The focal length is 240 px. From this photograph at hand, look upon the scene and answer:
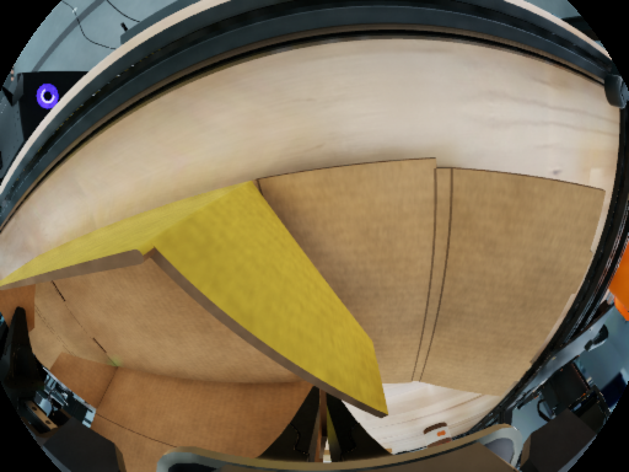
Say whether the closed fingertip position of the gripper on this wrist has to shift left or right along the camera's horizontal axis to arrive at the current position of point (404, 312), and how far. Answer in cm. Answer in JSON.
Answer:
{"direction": "right", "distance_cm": 4.0}

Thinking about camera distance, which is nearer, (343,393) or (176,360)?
(343,393)

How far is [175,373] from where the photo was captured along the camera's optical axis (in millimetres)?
166

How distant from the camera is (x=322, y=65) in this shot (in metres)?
0.074

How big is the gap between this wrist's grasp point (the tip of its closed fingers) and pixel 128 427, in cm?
18.9

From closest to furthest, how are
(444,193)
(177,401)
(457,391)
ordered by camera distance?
(444,193)
(177,401)
(457,391)

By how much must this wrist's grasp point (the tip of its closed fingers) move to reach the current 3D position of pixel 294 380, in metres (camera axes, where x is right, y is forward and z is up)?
(-0.019, 0.051, -0.026)

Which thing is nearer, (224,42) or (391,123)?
(224,42)

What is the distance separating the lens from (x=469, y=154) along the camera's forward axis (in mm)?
89

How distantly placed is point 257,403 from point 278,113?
18.7cm

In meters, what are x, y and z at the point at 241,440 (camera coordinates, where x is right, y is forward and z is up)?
(-0.051, 0.118, -0.143)

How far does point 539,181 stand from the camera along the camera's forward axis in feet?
0.172

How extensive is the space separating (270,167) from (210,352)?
133 millimetres

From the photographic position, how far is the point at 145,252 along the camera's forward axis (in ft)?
0.097

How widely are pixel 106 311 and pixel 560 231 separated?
10.78 inches

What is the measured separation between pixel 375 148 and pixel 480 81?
0.063m

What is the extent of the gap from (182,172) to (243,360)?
0.128 meters

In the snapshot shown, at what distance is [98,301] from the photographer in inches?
5.02

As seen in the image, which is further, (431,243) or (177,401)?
(177,401)

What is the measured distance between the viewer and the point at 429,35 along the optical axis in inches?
2.38

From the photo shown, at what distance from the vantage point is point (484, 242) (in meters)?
0.074

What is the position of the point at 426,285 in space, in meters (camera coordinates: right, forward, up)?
(0.050, 0.097, -0.022)

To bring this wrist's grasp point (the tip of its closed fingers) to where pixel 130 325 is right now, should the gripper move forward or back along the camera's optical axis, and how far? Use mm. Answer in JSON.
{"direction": "forward", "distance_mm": 28}

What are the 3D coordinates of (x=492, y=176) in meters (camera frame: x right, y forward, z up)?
(0.059, 0.063, 0.020)

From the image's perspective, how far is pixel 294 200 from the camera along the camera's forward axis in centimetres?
9.1

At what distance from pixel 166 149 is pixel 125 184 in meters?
0.033

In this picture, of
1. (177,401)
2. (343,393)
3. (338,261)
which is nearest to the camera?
(343,393)
